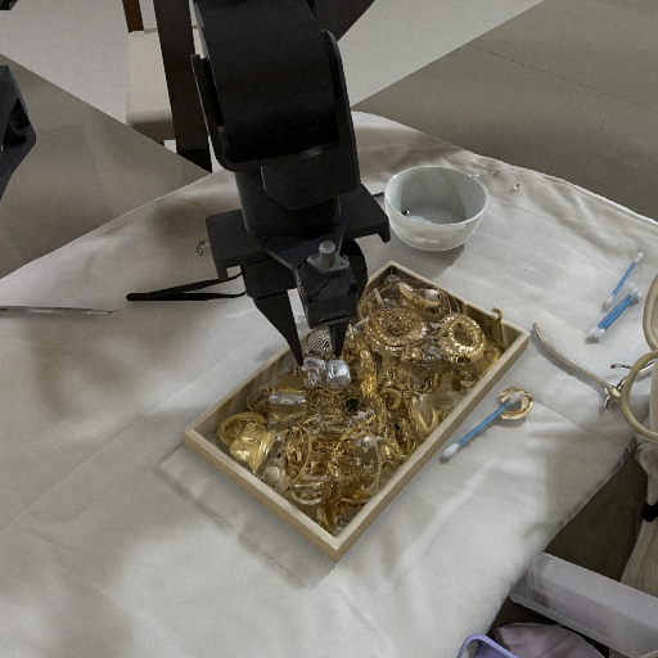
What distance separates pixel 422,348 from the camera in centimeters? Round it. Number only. 50
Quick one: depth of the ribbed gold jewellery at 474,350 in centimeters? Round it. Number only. 50
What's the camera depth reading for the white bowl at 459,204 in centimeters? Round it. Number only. 63
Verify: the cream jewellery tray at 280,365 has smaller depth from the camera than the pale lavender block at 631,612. no
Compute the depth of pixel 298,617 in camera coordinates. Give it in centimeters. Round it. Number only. 38
